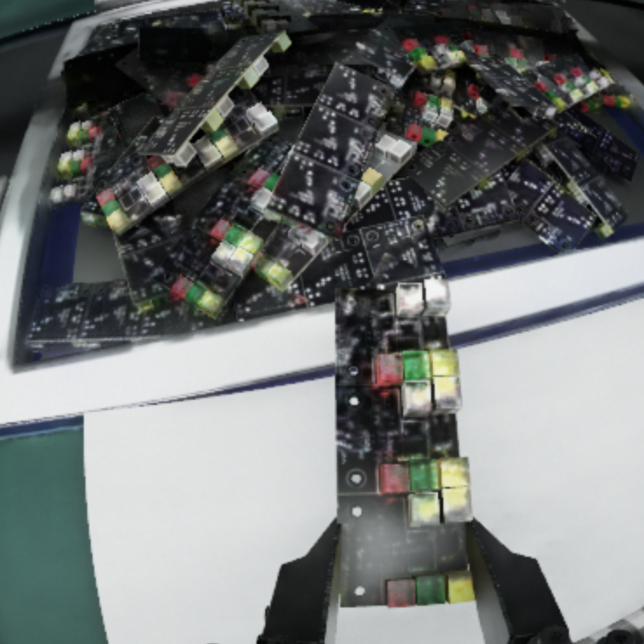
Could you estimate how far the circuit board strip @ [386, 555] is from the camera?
That's 131 mm.
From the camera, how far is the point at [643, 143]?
I'd estimate 309 mm.
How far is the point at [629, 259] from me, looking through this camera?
Roughly 234 mm from the viewpoint.
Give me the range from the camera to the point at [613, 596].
About 167 mm from the camera.
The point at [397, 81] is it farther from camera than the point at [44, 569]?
Yep
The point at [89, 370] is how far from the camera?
Depth: 211 mm.
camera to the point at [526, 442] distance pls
203 mm.
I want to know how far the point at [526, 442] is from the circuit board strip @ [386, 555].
105 mm or so.
